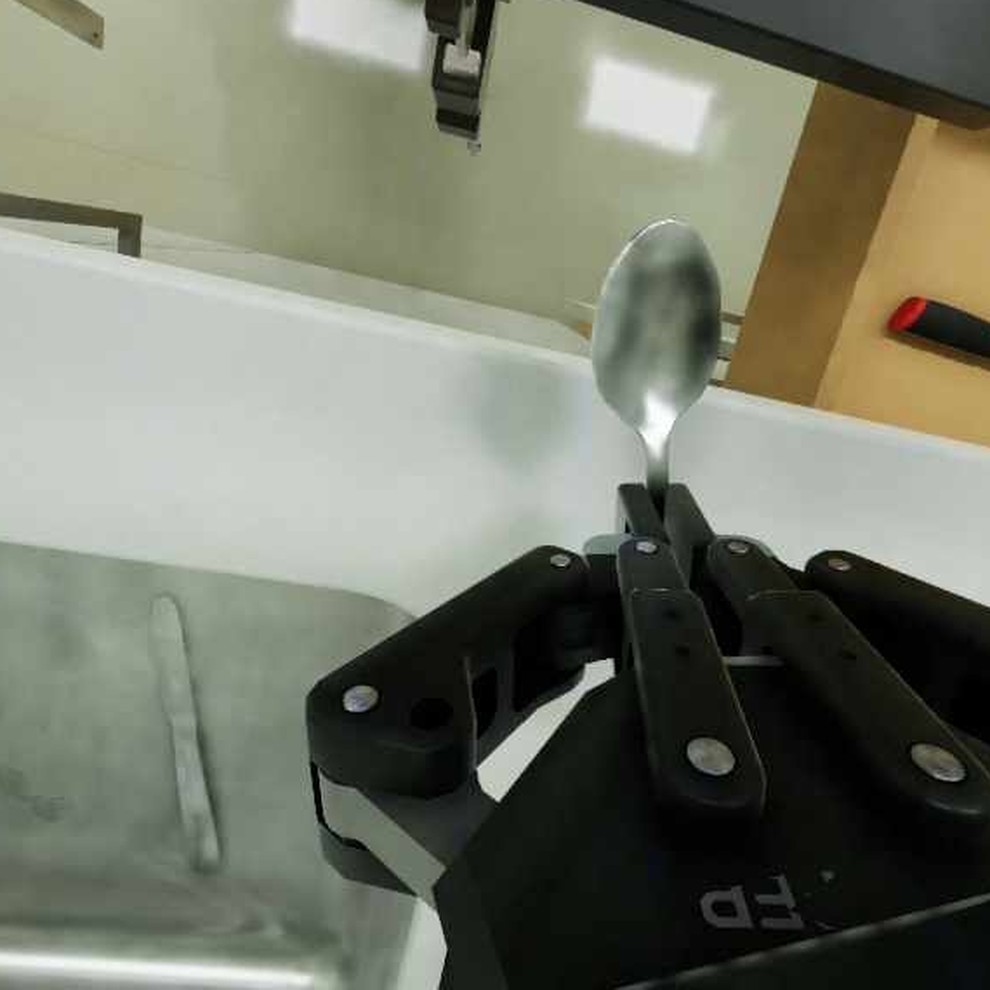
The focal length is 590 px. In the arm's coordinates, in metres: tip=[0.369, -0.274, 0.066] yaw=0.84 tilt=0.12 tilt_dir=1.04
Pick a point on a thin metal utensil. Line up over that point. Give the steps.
Thin metal utensil: at (165, 619)
Spot straight below the gripper: (609, 460)
Error right in the picture ≈ -0.237 m
Error up in the picture ≈ -0.142 m
Picture right, in the arm's axes = (cos(yaw), sin(yaw)) = (cos(0.84), sin(0.84)) = (0.667, 0.745)
Picture up, in the arm's axes = (-sin(yaw), cos(yaw)) = (-0.745, 0.667)
Move = error right × picture right + error up × picture up = -0.237 × (0.667, 0.745) + (-0.142) × (-0.745, 0.667) = (-0.052, -0.271) m
New position = tip + move = (0.369, -0.274) + (-0.052, -0.271) = (0.317, -0.545) m
Distance to move = √((-0.052)² + (-0.271)²) = 0.276 m
Lined up before the move (within 0.02 m)? 0.276 ≥ 0.02, so no
